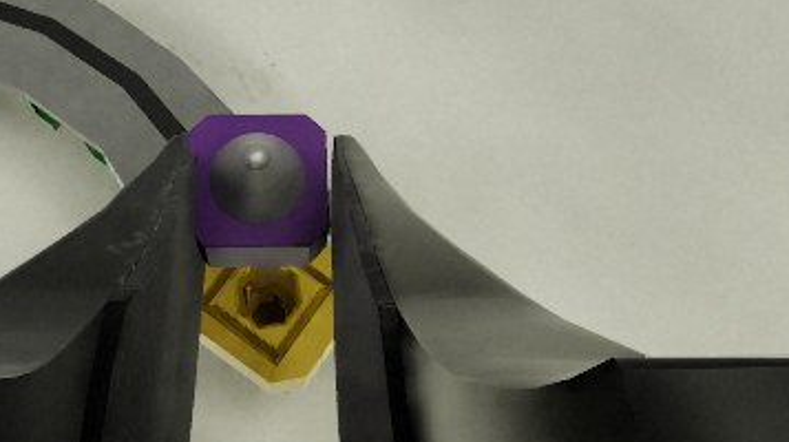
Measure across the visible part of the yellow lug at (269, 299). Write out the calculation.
Actual span ≈ 1.7 cm
Edges: (234, 273), (302, 324)
Span in the image = √((302 − 234)² + (324 − 273)²) = 85 px
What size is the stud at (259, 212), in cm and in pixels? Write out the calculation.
Actual span ≈ 2.3 cm
Edges: (257, 115), (261, 267)
Span in the image = √((261 − 257)² + (267 − 115)²) = 152 px
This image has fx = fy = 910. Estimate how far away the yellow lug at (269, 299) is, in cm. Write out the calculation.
Depth = focal length × actual span ÷ span in the image = 910 × 1.7 ÷ 85 = 18.2 cm
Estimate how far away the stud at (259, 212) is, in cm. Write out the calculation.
Depth = focal length × actual span ÷ span in the image = 910 × 2.3 ÷ 152 = 13.8 cm
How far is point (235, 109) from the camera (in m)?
0.251
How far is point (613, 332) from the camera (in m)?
0.224
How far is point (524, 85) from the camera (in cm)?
25.4
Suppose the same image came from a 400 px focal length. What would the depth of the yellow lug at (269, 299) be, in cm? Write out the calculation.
Depth = focal length × actual span ÷ span in the image = 400 × 1.7 ÷ 85 = 8.0 cm
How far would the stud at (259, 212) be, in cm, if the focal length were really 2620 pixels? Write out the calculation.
Depth = focal length × actual span ÷ span in the image = 2620 × 2.3 ÷ 152 = 39.6 cm
